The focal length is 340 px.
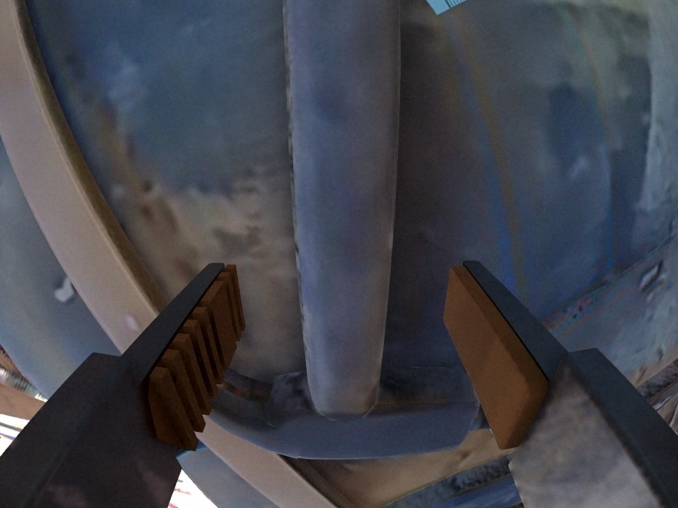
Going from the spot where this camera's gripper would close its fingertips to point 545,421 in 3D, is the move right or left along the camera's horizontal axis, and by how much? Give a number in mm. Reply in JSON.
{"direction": "right", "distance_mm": 26}

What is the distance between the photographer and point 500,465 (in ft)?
0.44

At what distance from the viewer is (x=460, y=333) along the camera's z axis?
0.207 ft

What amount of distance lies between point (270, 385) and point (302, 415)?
2.3 centimetres

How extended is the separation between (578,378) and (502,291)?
29 mm

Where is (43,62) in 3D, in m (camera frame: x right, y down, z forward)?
(-0.099, -0.064, 0.069)

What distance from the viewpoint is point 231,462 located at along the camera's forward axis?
0.12 metres

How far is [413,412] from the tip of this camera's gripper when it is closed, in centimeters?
4.7

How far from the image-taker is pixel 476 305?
55 millimetres

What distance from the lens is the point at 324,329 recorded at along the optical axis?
3.04 inches

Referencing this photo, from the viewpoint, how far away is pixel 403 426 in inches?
3.69

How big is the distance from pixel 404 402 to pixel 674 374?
177mm

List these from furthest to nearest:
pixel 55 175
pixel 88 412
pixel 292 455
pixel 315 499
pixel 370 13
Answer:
pixel 315 499, pixel 292 455, pixel 55 175, pixel 370 13, pixel 88 412

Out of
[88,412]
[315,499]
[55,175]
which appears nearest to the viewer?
[88,412]

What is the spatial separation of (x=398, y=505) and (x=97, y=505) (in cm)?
17.6

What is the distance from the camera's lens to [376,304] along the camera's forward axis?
0.247 feet

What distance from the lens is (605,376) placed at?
28mm

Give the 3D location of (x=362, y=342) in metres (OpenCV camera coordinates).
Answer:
(0.006, 0.021, 0.079)

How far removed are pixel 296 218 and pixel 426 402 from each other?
6.7cm

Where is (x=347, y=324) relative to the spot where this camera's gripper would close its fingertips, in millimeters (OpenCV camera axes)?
(1, 7, 3)

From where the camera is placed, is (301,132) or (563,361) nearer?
(563,361)

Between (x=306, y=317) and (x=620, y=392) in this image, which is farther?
(x=306, y=317)

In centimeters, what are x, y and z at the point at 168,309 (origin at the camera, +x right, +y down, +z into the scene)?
(-3.0, 1.0, 5.3)

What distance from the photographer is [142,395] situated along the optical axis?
36 millimetres

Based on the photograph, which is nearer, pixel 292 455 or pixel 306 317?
pixel 306 317

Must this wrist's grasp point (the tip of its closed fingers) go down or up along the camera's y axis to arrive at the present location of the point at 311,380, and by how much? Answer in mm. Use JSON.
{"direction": "down", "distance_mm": 25}

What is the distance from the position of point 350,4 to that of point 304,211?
42 mm
